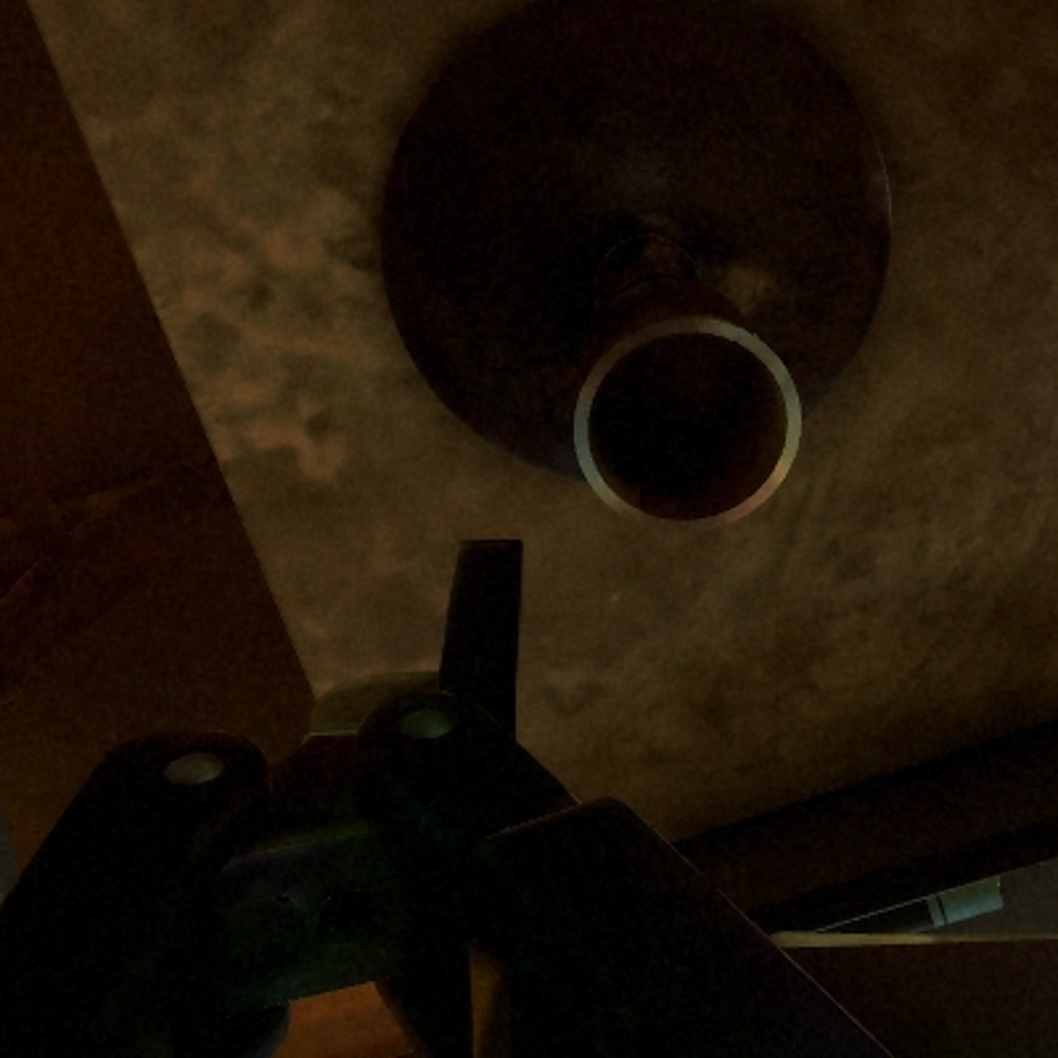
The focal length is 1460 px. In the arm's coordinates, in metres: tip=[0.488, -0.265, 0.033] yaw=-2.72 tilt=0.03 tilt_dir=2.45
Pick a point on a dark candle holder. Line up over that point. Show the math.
Dark candle holder: pixel (625, 138)
Spot straight below the gripper: (702, 340)
Error right in the picture ~ -0.014 m
Error up in the picture ~ 0.036 m
Picture right, in the arm's axes = (cos(yaw), sin(yaw)) = (cos(-2.72), sin(-2.72)) = (-0.912, -0.409)
Picture up, in the arm's axes = (-sin(yaw), cos(yaw)) = (0.409, -0.912)
Move = error right * picture right + error up * picture up = -0.014 * (-0.912, -0.409) + 0.036 * (0.409, -0.912) = (0.027, -0.027) m
Target = tip + move = (0.488, -0.265) + (0.027, -0.027) = (0.515, -0.292) m
Distance to move = sqrt(0.027**2 + (-0.027)**2) = 0.038 m
Lined up already (within 0.02 m)? 0.038 >= 0.02, so no
